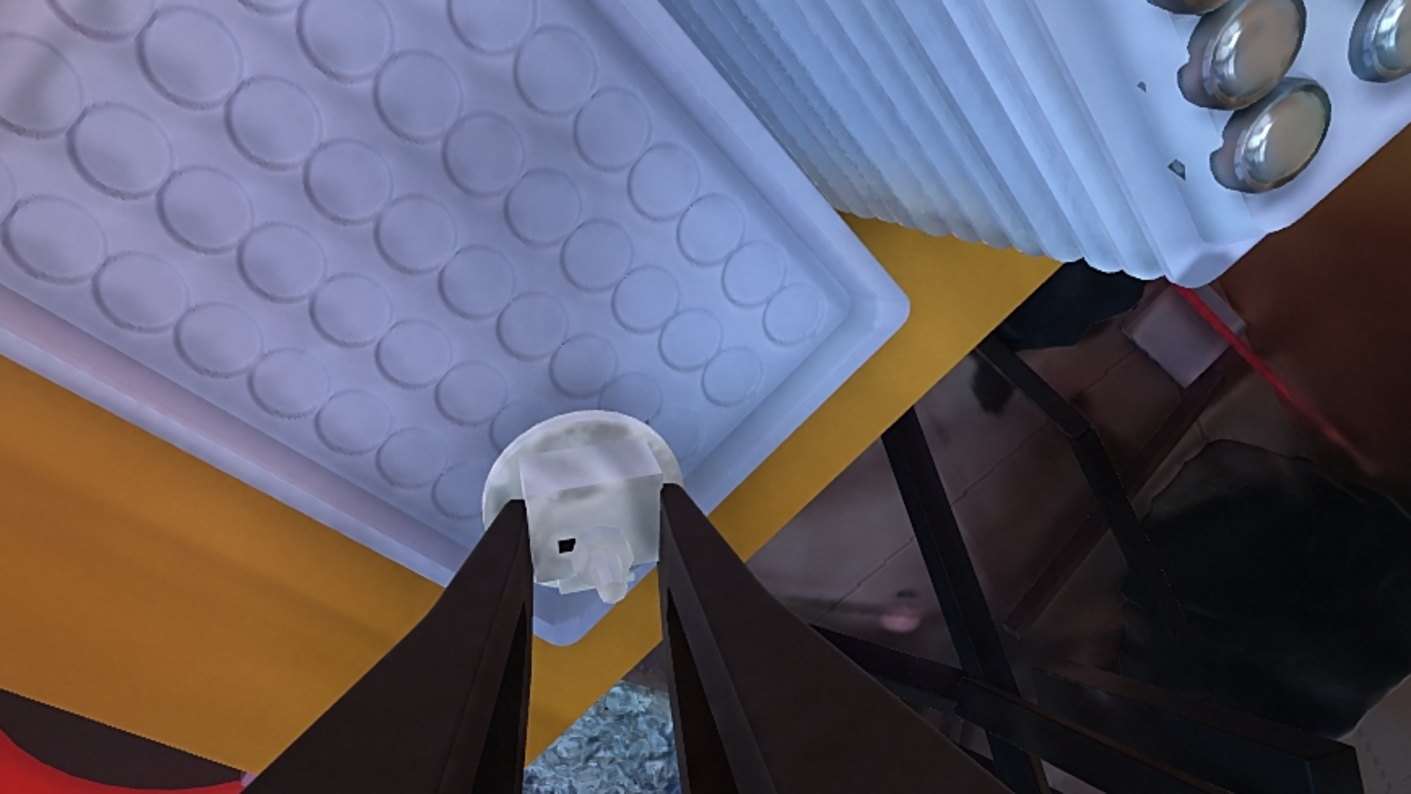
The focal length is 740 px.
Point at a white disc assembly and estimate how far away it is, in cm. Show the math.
Position in the image: (555, 462)
Endpoints: (548, 585), (611, 411)
Size in pixels = sqrt((611 - 548)^2 + (585 - 411)^2) = 185 px
Real size: about 2.7 cm
Depth = focal length * real size / size in pixels = 740 * 2.7 / 185 = 10.8 cm
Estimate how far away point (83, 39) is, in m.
0.096
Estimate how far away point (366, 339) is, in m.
0.124
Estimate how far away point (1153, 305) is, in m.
0.890
